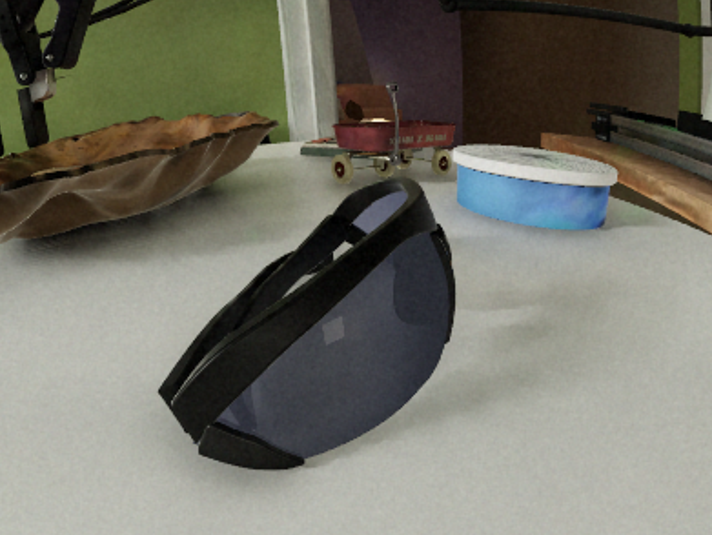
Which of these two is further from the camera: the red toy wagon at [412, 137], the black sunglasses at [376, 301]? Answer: The red toy wagon.
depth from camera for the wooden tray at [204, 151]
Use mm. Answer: About 266mm.
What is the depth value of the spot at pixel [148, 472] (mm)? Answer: About 84mm.
